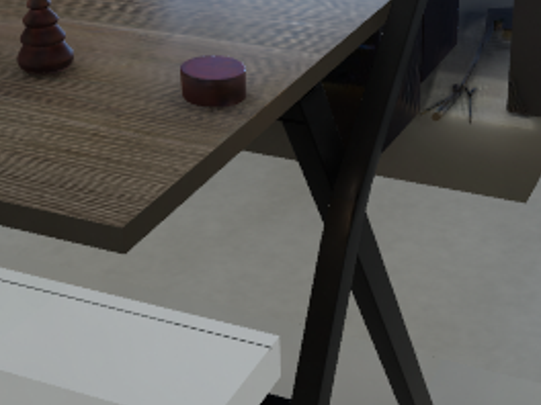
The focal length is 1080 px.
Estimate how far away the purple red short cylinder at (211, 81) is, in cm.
63.1
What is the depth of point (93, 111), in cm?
61.6
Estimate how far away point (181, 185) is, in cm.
54.3
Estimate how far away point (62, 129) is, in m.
0.594
